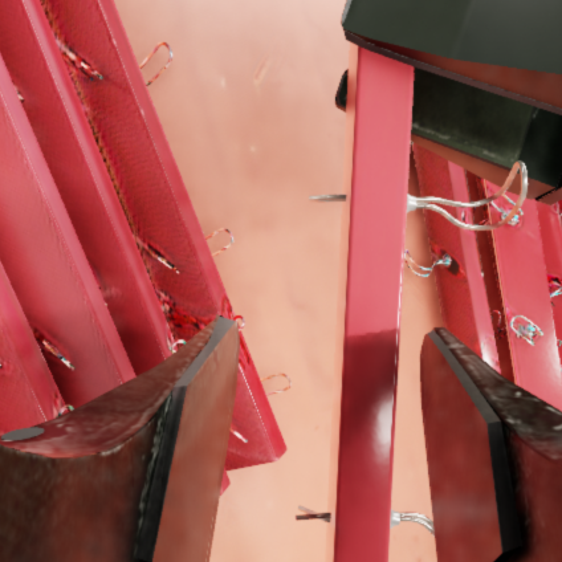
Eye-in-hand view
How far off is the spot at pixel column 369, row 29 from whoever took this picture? The depth is 15.7 cm.
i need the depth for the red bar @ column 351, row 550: 14.8 cm.
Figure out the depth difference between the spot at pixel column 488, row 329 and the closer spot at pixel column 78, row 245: My estimate is 18.1 cm.
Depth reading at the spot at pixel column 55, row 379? Roughly 24.5 cm.
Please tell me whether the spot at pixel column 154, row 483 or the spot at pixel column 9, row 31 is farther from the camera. The spot at pixel column 9, row 31.
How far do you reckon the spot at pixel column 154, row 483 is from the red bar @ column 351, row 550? I get 8.1 cm.
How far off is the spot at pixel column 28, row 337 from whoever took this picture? Roughly 23.7 cm.
